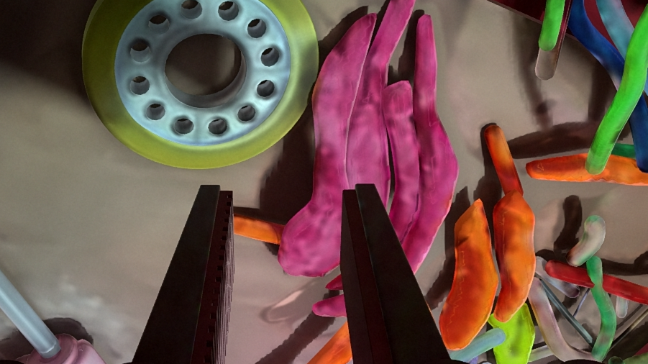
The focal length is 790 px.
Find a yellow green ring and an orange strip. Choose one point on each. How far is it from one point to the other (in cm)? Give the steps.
Yellow green ring: at (157, 129), depth ≈ 23.1 cm
Orange strip: at (514, 218), depth ≈ 27.0 cm
Difference across the image ≈ 11.9 cm
Depth difference = 27.0 - 23.1 = 3.9 cm
Distance = √(difference across the image² + depth difference²) = √(11.9² + 3.9²) = 12.5 cm
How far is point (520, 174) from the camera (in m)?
0.278
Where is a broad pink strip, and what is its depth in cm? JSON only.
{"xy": [298, 252], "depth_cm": 25.8}
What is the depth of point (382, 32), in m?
0.228
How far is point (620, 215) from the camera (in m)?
0.302
